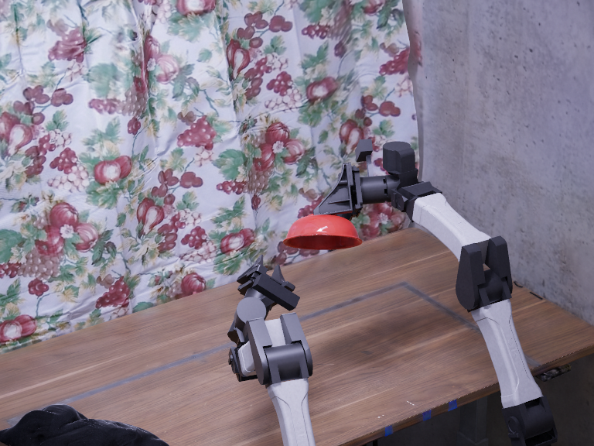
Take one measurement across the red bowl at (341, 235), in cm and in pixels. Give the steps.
Actual span: about 14.1 cm
Opposite edges: (288, 231), (357, 233)
Span in the image = sqrt((357 - 288)^2 + (233 - 231)^2) = 69 px
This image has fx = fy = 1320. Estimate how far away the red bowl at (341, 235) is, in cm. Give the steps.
Depth = focal length * actual span / span in the image = 1320 * 14.1 / 69 = 269.7 cm
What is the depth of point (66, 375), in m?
2.915
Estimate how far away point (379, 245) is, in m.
3.470
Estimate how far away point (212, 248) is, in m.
3.244
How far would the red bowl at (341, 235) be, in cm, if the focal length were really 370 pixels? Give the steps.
Depth = focal length * actual span / span in the image = 370 * 14.1 / 69 = 75.6 cm
